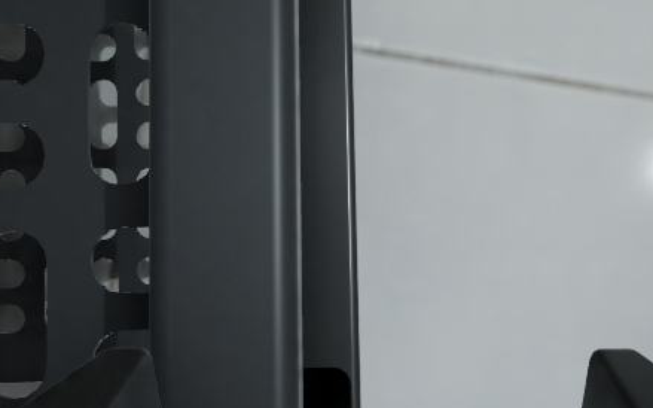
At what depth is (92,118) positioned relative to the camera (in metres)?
0.37

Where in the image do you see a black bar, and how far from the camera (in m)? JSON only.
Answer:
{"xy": [223, 361], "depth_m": 0.108}

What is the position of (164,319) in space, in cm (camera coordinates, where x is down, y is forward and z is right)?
(1.7, 10.9, -2.4)

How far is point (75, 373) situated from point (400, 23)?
32.7cm

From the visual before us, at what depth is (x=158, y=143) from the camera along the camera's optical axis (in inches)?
4.38

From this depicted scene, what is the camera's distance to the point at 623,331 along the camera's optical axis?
14.04 inches

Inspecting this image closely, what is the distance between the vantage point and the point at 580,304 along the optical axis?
14.10 inches

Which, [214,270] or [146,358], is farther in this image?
[214,270]

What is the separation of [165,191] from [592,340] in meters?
0.30

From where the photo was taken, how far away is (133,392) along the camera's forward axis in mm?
70

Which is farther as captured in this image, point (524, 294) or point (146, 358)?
point (524, 294)

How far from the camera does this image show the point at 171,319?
0.355 ft

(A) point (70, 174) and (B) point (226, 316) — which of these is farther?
(A) point (70, 174)

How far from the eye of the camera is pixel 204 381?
107 mm

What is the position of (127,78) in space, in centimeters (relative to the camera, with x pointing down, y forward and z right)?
(-5.2, 31.6, -8.3)

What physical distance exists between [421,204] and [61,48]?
247 millimetres

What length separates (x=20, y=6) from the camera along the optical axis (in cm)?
13.8

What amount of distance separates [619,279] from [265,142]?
0.976 ft
